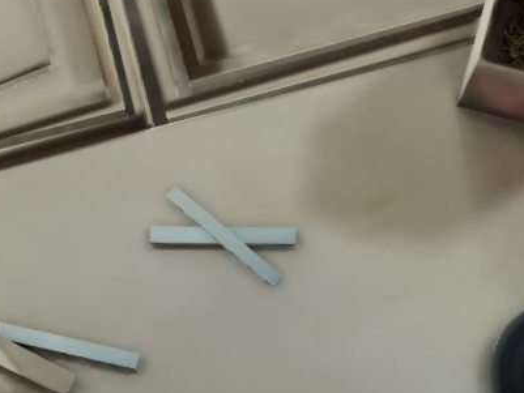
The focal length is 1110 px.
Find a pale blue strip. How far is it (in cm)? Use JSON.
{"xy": [230, 246], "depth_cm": 92.4}
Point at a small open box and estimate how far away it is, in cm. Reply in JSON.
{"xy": [486, 85], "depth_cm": 89.1}
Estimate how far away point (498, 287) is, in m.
0.914
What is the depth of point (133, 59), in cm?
97.7
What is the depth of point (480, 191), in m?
0.932
